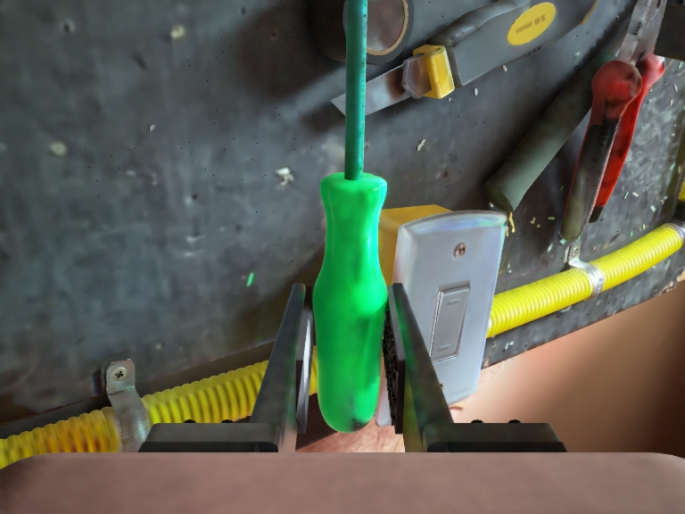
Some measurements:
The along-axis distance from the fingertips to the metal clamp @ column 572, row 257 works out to 0.237 m.
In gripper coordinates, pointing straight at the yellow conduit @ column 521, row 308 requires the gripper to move down.
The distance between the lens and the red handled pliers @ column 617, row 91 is 0.354 m.
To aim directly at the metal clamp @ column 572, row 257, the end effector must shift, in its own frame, down.
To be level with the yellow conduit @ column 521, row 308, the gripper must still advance 0.169 m.
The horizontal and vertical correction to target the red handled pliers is 0.162 m right and 0.059 m up.
